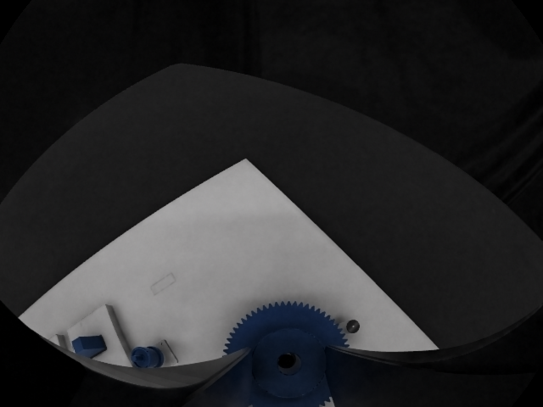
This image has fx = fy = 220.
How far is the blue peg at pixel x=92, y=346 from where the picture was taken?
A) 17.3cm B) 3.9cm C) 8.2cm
C)
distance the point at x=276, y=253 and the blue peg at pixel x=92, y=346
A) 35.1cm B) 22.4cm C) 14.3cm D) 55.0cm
C)
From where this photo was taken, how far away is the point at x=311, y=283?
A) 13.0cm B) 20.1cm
A)
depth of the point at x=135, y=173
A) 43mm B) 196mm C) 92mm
B)
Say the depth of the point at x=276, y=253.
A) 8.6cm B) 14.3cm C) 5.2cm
B)
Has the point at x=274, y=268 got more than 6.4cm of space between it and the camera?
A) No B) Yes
B)
